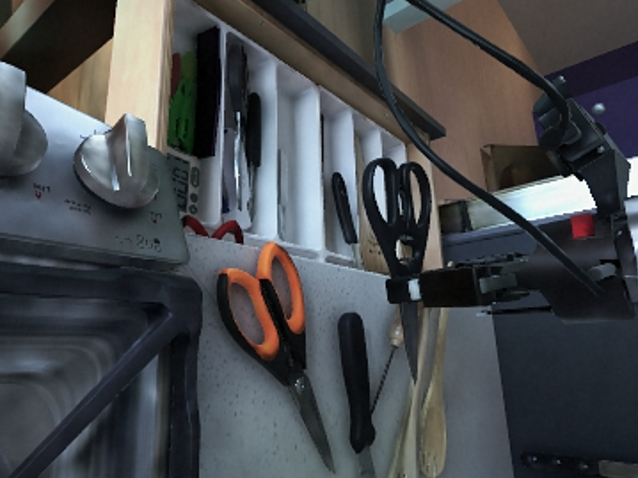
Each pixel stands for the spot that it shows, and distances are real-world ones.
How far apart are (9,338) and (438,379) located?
1.628ft

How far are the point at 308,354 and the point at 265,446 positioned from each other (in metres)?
0.090

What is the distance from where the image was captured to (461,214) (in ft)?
3.075

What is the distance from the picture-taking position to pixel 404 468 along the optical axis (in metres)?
0.509

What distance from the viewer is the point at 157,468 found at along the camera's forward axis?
0.288 meters

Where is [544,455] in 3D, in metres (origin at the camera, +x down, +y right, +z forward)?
(0.340, 0.355, 0.733)

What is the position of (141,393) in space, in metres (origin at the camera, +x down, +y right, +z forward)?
(0.099, -0.114, 0.297)

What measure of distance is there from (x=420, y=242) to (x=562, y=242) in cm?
13.4

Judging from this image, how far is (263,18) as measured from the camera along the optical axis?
0.594 m

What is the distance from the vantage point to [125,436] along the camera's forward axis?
0.292m

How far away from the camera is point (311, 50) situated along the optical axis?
666 millimetres

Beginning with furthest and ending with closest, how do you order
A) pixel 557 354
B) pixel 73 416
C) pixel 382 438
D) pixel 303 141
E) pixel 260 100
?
pixel 557 354 → pixel 303 141 → pixel 260 100 → pixel 382 438 → pixel 73 416

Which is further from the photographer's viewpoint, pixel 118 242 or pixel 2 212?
pixel 118 242

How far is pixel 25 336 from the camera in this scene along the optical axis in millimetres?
268

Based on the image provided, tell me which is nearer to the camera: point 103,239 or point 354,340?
point 103,239

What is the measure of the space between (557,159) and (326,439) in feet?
0.993

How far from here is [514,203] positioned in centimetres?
87.3
